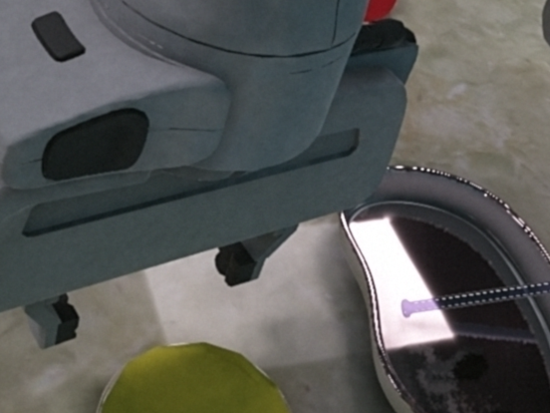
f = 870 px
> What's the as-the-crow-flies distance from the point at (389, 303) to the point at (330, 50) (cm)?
23.8cm.
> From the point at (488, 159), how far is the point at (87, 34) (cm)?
39.5cm.
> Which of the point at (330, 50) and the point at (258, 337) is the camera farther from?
The point at (258, 337).
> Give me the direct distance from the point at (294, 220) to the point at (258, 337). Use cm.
8.8cm.
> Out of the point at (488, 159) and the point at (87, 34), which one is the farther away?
The point at (488, 159).
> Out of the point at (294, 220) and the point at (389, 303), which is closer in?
The point at (294, 220).
